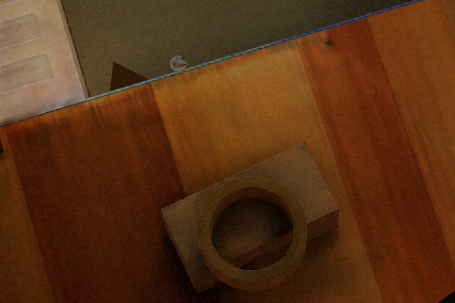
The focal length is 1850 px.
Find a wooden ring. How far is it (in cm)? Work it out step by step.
Position in the image: (257, 190)
Endpoints: (251, 176), (251, 290)
Span in pixels = 290 - 176 = 114 px
Actual span ~ 4.2 cm
Distance = focal length * actual span / span in pixels = 1850 * 4.2 / 114 = 68.2 cm
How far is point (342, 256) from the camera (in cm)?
71.2
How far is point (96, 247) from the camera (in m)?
0.71
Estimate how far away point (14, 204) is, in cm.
71.7
